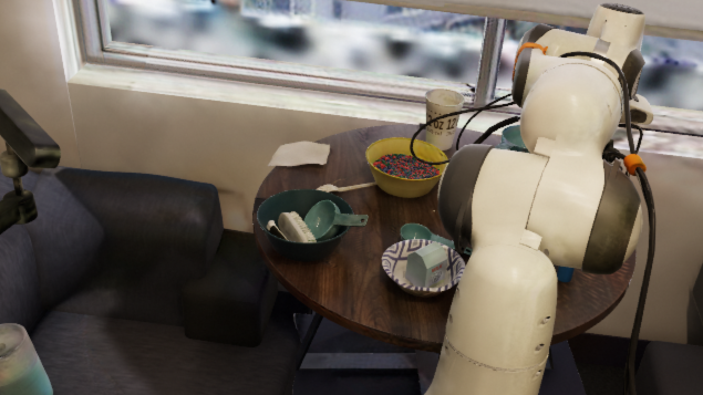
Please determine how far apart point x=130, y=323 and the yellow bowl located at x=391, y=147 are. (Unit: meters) 0.98 m.
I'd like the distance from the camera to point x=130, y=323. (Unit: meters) 2.20 m.
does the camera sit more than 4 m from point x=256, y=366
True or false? False.
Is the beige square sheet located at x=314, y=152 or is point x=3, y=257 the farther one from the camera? Point x=3, y=257.
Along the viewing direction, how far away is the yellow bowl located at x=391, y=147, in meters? 1.69 m.
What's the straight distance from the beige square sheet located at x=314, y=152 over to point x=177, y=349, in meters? 0.75 m.
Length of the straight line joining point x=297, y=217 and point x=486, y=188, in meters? 0.71 m.
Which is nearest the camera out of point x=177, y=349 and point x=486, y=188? Point x=486, y=188.
